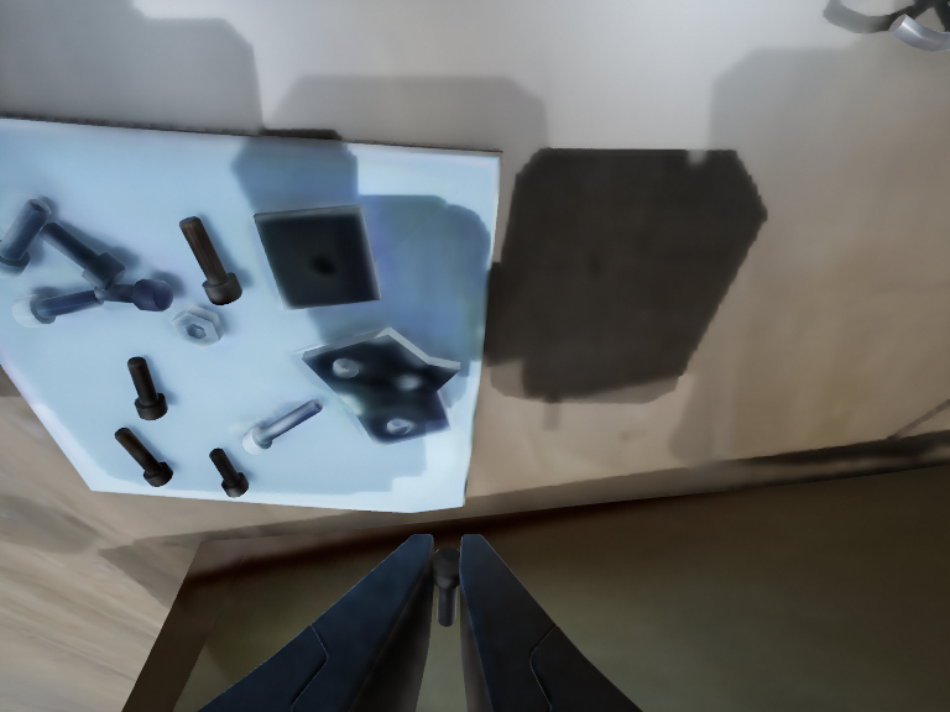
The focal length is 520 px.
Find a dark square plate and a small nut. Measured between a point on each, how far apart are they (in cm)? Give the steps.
Dark square plate: pixel (303, 242), depth ~ 10.2 cm
Small nut: pixel (204, 336), depth ~ 11.7 cm
Offset across the image ~ 3.3 cm
Depth offset = 11.7 - 10.2 = 1.5 cm
Total distance = sqrt(offset across the image**2 + depth offset**2) = sqrt(3.3**2 + 1.5**2) = 3.6 cm
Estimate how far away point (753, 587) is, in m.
0.138
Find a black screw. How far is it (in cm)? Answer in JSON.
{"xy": [448, 589], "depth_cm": 10.0}
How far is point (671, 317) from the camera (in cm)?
11.8
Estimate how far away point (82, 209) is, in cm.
10.0
